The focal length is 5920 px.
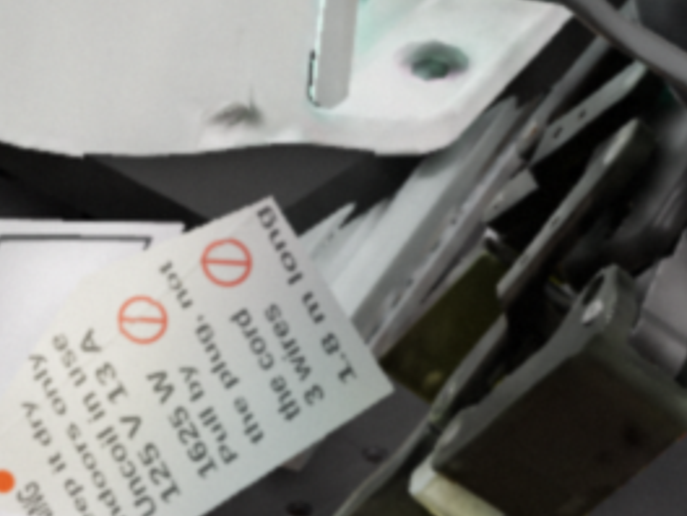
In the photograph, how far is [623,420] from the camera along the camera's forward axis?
1067mm

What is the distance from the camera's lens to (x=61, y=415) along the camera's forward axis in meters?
1.189

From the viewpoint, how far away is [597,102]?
1.131m

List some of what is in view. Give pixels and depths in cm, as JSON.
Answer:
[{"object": "white warning tag", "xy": [40, 342], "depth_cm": 118.7}]

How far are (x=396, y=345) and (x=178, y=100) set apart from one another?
0.405ft

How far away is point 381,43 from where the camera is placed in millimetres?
1311

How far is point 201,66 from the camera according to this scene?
1.282m

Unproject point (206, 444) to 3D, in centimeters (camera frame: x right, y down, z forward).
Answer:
(-2.7, 3.7, 118.7)

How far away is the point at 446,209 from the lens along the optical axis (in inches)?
51.38

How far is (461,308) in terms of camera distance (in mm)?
1175

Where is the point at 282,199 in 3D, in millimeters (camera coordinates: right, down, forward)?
(-13, -13, 1277)

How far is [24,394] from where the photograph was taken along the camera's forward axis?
3.904 ft
